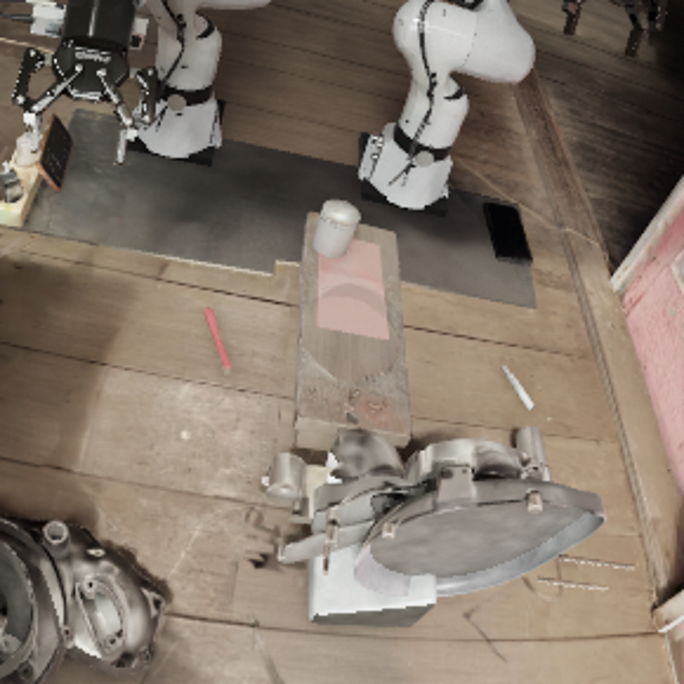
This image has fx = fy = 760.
Q: What's the depth of the large grey engine case seen at <503, 496> in this frame?
A: Estimated at 2.3 feet.
Q: Is it pixel <550, 529> or pixel <487, 286> that's closer to the camera?
A: Pixel <550, 529> is in front.
Q: Please identify which of pixel <635, 107> and pixel <546, 385> is nearest the camera.
A: Pixel <546, 385> is in front.
Q: From the camera, how far is the dark grey mat seen at <277, 196>?
A: The camera is 4.5 feet from the dark grey mat seen at <277, 196>.
Q: Work out how far pixel <329, 182> is from the camera's viewpoint.
A: 4.7 feet or so.
Q: In this image, is pixel <475, 97> over 12 feet away from the camera? Write 1 for yes and 0 for no.
A: 0
